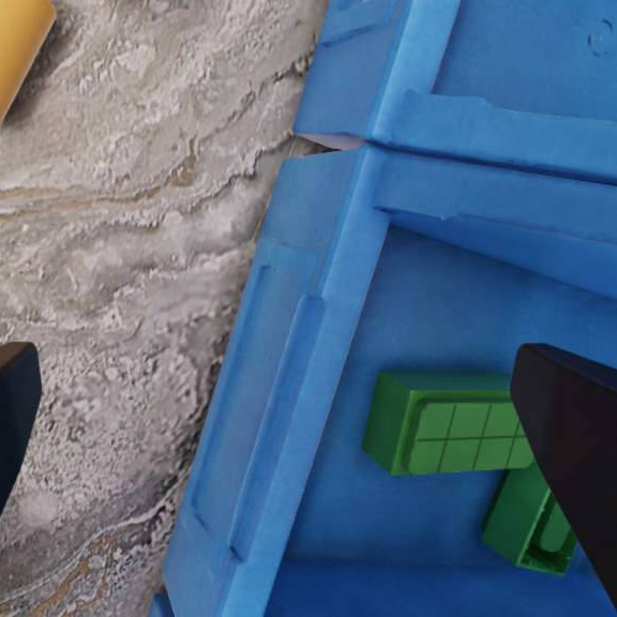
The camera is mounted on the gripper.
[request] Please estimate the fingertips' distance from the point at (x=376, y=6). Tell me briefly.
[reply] 10.5 cm away.
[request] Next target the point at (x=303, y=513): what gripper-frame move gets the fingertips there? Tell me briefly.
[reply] I'd say 1.7 cm right, 10.7 cm down and 8.7 cm forward.
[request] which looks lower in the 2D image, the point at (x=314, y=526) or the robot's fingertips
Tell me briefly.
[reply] The point at (x=314, y=526) is lower in the 2D image.
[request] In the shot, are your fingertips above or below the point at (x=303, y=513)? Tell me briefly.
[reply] In the shot, the fingertips are above the point at (x=303, y=513).
